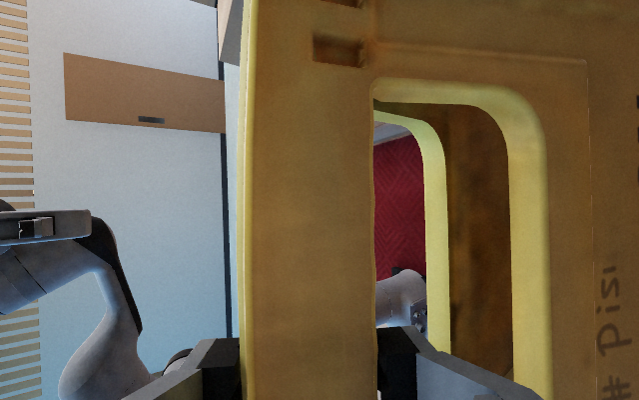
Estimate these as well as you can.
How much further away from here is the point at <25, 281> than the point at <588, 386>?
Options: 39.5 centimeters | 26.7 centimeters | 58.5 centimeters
26.7 centimeters
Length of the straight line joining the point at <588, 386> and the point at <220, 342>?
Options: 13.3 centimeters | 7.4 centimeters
13.3 centimeters
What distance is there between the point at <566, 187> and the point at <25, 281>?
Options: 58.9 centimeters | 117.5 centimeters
58.9 centimeters
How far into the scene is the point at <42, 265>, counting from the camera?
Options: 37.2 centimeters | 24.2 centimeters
37.2 centimeters
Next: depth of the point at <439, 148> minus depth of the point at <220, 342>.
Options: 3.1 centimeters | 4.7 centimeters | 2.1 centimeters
4.7 centimeters
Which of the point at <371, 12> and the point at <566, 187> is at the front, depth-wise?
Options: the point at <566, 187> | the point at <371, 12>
the point at <371, 12>
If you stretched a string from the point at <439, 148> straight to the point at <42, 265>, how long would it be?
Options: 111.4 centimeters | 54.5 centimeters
54.5 centimeters
